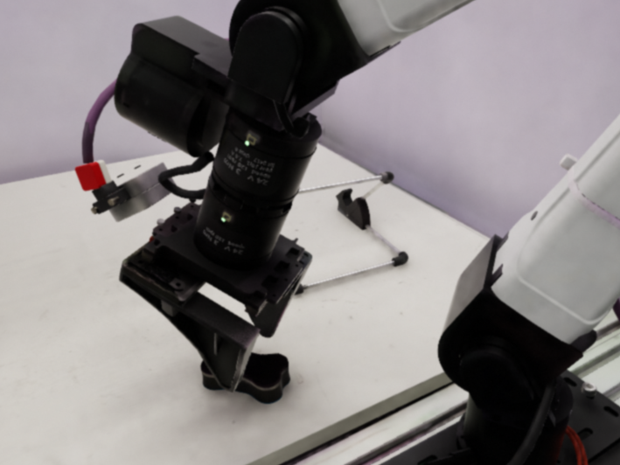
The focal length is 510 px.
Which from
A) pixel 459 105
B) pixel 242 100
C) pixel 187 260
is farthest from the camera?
pixel 459 105

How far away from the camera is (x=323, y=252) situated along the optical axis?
24.91 inches

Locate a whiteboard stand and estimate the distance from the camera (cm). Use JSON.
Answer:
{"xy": [359, 204], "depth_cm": 66.8}

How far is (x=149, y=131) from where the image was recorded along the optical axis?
0.327 metres

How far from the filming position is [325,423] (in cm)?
40.3

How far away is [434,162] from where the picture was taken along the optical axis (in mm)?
827

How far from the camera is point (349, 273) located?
1.886 feet

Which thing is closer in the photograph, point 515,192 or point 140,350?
point 140,350

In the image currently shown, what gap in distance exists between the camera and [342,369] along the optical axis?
0.455 m

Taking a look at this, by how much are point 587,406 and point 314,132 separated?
29.4 centimetres

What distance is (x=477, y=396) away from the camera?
290 mm

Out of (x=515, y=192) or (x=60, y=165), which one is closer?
(x=515, y=192)

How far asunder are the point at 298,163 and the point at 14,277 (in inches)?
18.22

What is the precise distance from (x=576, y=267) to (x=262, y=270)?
0.644 ft

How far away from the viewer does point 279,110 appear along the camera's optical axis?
0.259 m

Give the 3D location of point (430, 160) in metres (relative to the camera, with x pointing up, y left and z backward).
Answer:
(0.117, -0.196, -0.834)

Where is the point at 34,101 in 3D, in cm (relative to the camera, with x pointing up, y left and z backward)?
(21.6, 45.4, -85.9)

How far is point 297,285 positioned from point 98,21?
67.6cm
